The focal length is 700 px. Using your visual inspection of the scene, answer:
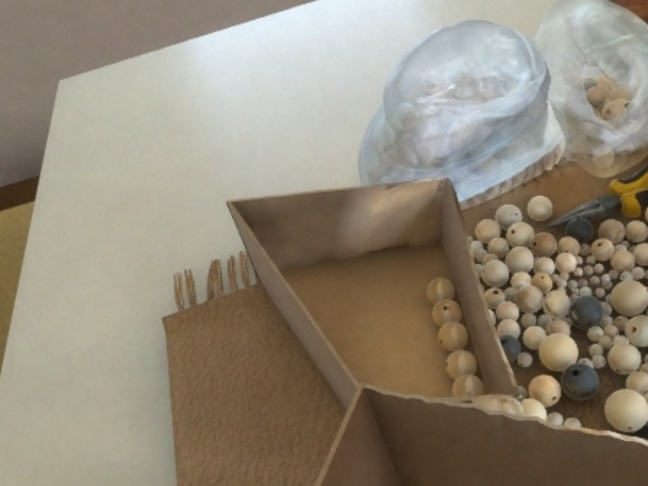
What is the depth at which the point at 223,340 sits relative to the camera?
0.66 metres

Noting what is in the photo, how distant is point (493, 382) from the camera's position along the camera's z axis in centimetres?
49.4

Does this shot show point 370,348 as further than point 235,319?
No

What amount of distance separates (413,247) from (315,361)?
0.485 ft

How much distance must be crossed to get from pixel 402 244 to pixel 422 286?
0.06 meters

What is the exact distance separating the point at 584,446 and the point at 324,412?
0.28 metres

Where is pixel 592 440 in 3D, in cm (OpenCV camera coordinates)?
(12.9, 9.5, 32.3)

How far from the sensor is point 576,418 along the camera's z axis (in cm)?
51.2

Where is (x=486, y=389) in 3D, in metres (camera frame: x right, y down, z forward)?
(0.126, 0.114, 0.532)

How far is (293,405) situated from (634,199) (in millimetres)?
365

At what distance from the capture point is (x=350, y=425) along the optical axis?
363mm

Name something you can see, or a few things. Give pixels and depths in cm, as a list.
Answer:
- bluish plastic bag (424, 129): 52.8 cm
- clear plastic bag (593, 45): 71.1 cm

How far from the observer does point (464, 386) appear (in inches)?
20.14

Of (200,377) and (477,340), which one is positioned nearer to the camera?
(477,340)

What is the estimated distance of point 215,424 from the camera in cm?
59.5

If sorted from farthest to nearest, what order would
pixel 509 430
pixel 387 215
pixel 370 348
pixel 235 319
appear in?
pixel 235 319 → pixel 387 215 → pixel 370 348 → pixel 509 430

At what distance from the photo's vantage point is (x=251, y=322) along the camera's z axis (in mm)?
670

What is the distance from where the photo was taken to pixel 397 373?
1.851 feet
